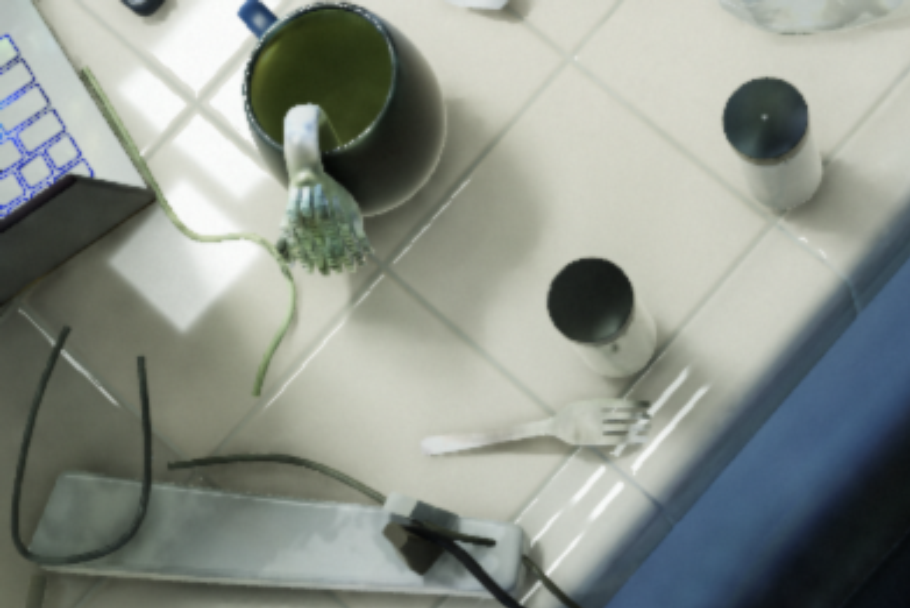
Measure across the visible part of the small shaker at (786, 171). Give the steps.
Real span ~ 4.3 cm
Edge pixels: (745, 185), (821, 160)
Apparent span = sqrt((821 - 745)**2 + (185 - 160)**2) = 80 px
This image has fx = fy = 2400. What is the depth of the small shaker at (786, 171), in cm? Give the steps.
Depth = focal length * real span / apparent span = 2400 * 4.3 / 80 = 129.0 cm
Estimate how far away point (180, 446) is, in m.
1.328
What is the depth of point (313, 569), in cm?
127.0
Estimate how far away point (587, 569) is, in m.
1.264
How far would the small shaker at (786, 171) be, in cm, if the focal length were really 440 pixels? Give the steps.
Depth = focal length * real span / apparent span = 440 * 4.3 / 80 = 23.6 cm
